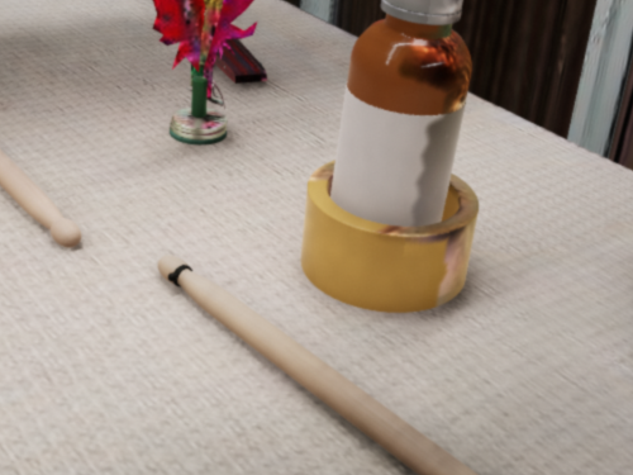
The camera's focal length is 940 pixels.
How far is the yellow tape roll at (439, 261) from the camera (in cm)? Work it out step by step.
Physical size: about 9.3 cm
Edges: (302, 229), (470, 249)
Size in pixels = sqrt((470 - 302)^2 + (249 - 229)^2) = 169 px
Depth = focal length * physical size / size in pixels = 940 * 9.3 / 169 = 51.7 cm
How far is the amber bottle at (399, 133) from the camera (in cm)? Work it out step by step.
Physical size: about 10.6 cm
Edges: (385, 223), (417, 23)
Size in pixels = sqrt((417 - 385)^2 + (223 - 23)^2) = 203 px
Depth = focal length * physical size / size in pixels = 940 * 10.6 / 203 = 49.1 cm
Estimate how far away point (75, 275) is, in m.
0.491
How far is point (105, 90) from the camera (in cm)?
70.3
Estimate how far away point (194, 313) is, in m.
0.478
